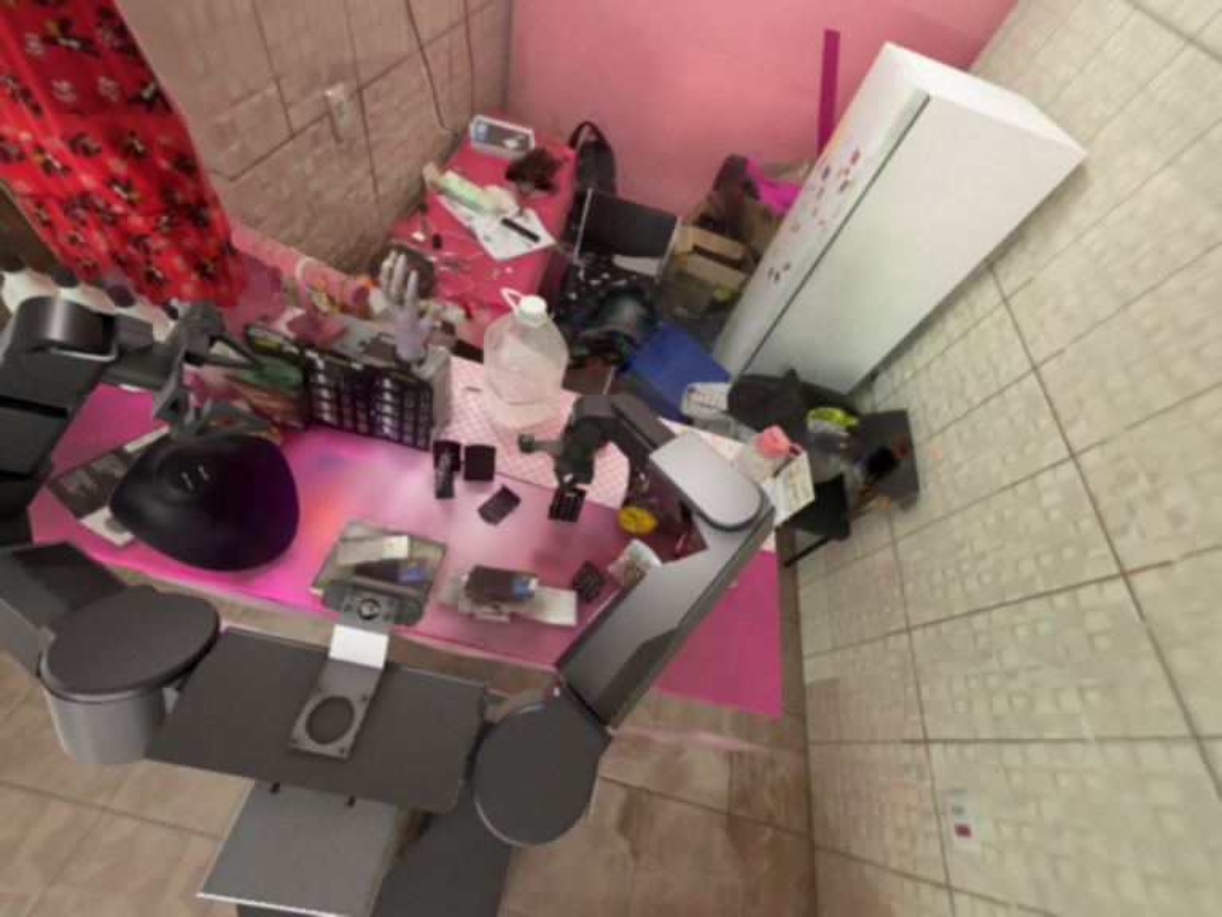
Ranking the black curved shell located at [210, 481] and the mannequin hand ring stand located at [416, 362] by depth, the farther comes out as the mannequin hand ring stand.
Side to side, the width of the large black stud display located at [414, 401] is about 117 mm.
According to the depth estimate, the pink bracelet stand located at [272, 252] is 802 mm from the camera.
